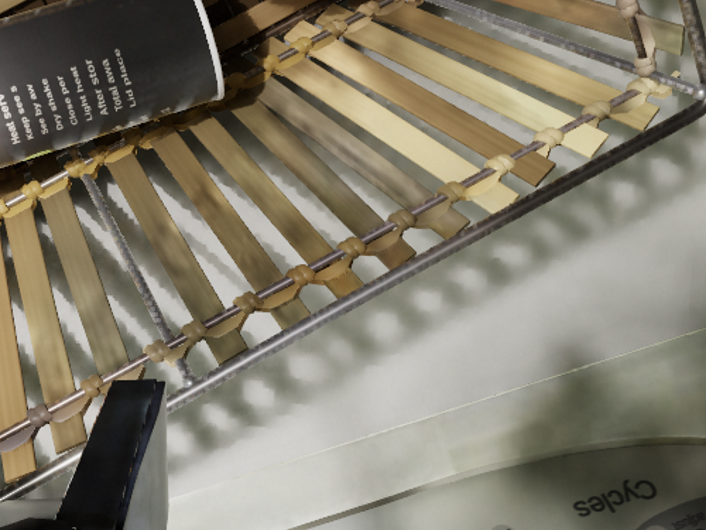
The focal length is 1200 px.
the point at [698, 461] distance from viewpoint:
45.5 centimetres
the point at [493, 451] observed depth:
46.0 centimetres
the point at [294, 112] depth estimate:
36.2 centimetres
straight-line distance the point at [475, 526] to the point at [294, 112]:
17.2 centimetres
